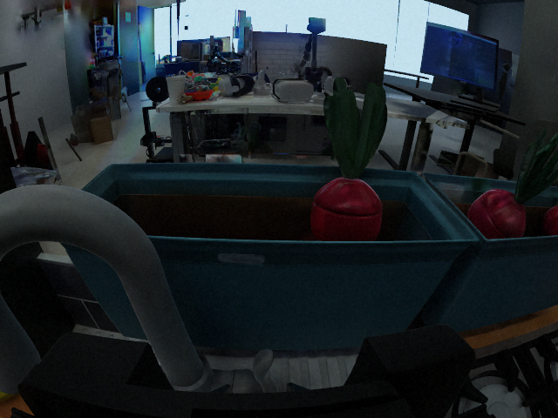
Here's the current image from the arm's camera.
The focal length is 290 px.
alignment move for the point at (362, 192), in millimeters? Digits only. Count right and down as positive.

68, -95

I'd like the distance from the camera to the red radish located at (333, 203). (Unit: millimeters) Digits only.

172

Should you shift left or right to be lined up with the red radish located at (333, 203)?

right

